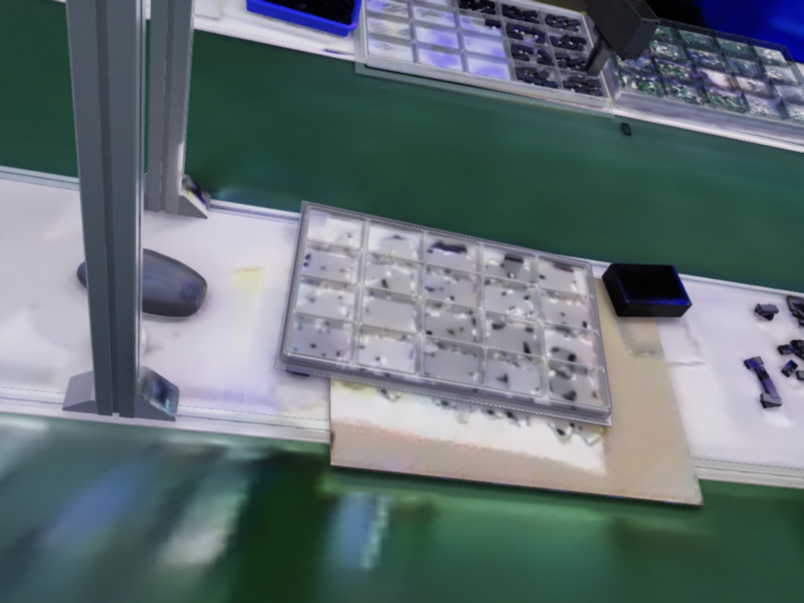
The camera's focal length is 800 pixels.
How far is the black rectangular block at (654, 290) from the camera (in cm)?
131.6
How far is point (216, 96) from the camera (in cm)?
136.0
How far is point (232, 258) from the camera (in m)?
1.157
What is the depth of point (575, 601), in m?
0.983
